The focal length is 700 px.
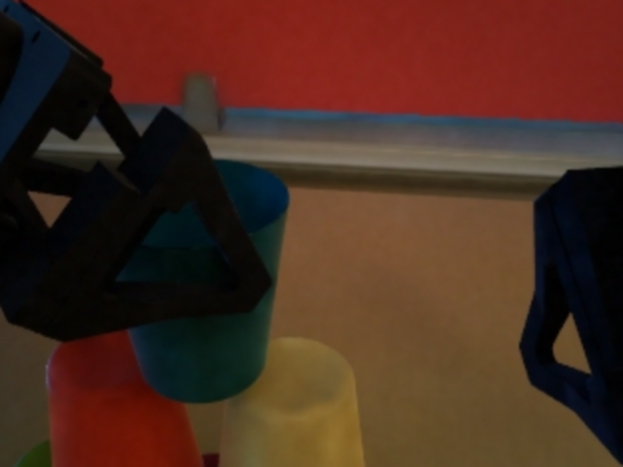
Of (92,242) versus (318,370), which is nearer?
(92,242)

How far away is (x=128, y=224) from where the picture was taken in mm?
175

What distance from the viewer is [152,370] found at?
10.72 inches

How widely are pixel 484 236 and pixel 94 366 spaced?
520 millimetres

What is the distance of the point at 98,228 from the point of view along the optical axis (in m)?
0.17

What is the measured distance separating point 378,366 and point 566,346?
0.16 meters

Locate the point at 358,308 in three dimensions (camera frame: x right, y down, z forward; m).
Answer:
(0.042, 0.067, 0.623)

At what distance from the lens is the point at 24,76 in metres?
0.18

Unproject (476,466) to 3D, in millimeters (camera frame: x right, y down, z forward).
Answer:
(110, 155, 467)

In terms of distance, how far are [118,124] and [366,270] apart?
0.42 m

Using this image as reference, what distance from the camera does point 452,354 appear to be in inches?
22.39

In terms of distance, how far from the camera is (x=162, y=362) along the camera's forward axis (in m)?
0.27

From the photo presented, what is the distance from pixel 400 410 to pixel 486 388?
72mm

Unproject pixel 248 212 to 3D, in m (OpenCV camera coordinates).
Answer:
(-0.027, -0.009, 0.296)

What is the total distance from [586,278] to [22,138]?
5.39 inches

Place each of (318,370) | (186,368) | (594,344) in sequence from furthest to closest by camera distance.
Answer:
(318,370)
(186,368)
(594,344)

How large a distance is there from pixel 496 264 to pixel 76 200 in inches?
22.21

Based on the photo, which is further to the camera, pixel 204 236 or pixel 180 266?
pixel 204 236

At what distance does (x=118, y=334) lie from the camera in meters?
0.32

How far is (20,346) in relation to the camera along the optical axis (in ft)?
1.86

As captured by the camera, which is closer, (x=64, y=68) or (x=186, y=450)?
(x=64, y=68)

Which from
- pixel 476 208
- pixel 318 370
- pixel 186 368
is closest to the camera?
pixel 186 368

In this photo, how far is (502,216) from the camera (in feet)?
2.55
